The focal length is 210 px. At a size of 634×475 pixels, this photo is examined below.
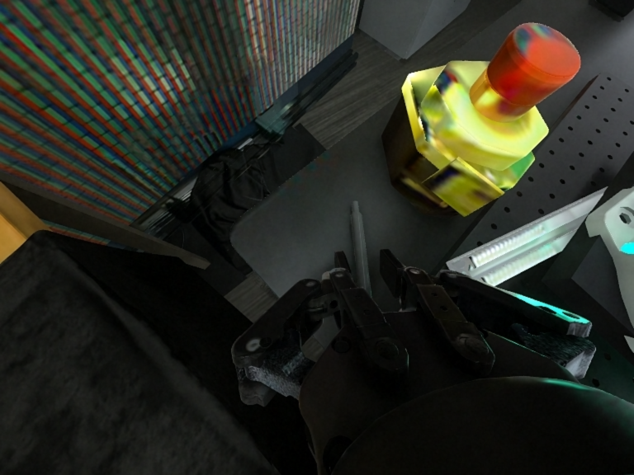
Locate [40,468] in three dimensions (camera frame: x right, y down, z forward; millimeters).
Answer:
(-178, 149, 134)

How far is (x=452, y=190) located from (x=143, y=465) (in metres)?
0.283

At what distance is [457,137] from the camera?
0.139m

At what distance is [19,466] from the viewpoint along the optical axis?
13.4 cm

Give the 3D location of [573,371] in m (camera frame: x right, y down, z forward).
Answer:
(0.091, 0.048, 0.074)

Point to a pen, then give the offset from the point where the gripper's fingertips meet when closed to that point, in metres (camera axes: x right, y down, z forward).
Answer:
[361,280], offset (0.000, 0.015, 0.001)

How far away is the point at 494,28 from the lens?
0.305m

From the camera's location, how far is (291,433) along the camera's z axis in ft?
0.659

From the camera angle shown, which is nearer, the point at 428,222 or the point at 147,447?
the point at 147,447

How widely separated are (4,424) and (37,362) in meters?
0.038

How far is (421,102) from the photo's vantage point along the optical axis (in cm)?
15.8

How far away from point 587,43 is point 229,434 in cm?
66.0

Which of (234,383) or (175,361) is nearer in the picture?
(175,361)

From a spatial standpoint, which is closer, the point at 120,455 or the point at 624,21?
the point at 120,455

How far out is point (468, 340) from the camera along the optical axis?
68 mm

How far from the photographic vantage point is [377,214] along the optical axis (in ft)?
0.658

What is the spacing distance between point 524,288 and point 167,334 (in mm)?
299

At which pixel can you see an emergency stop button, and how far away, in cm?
[477, 116], 13.7 cm

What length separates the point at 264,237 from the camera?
184mm
